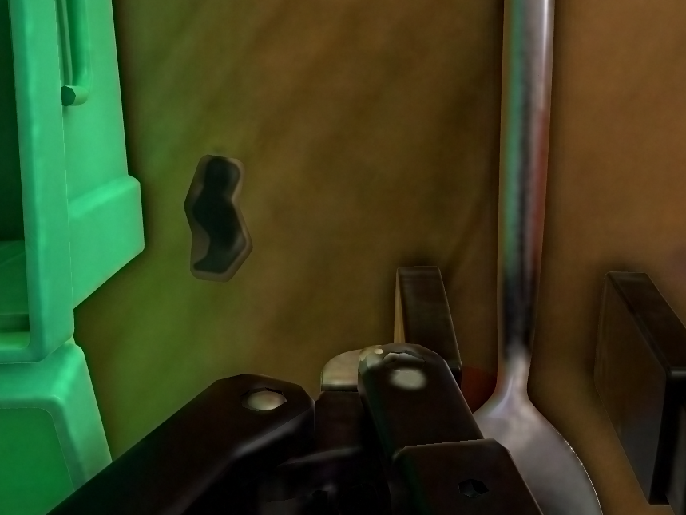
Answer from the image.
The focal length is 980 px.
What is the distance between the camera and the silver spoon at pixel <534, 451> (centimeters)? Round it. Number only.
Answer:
17
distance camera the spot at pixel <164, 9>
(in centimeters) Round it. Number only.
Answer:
17
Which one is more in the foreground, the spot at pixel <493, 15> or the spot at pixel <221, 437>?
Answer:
spot at pixel <221, 437>
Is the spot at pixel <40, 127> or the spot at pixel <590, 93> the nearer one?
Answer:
spot at pixel <40, 127>
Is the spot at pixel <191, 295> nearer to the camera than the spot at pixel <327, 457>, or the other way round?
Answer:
spot at pixel <327, 457>
